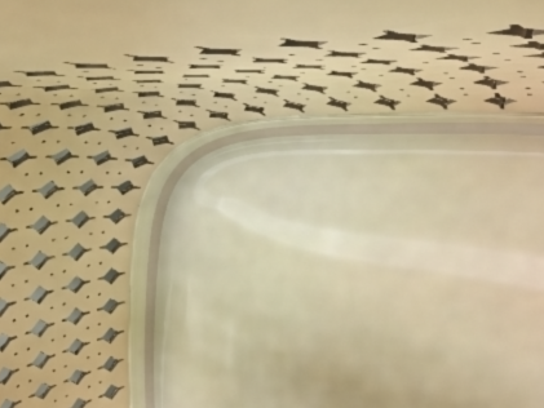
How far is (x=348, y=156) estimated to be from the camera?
0.190m

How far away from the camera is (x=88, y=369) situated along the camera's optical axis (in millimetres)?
212

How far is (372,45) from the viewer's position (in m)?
0.092

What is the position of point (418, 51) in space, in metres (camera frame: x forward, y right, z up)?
(0.100, 0.020, 0.022)

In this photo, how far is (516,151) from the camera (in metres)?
0.172

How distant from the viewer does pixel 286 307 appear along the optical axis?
0.199 m

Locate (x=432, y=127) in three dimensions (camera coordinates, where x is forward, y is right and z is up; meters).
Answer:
(0.178, 0.040, 0.019)

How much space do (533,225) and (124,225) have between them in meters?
0.123

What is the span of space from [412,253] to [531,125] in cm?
4.2

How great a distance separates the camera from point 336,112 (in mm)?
180

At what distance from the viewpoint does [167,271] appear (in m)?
0.224

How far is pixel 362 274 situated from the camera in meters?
0.188

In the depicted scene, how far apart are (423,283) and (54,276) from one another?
0.374 ft

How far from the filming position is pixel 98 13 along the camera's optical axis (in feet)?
0.208

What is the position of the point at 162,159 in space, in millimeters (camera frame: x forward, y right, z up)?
(205, -38, 15)

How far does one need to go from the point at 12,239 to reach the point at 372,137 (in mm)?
110
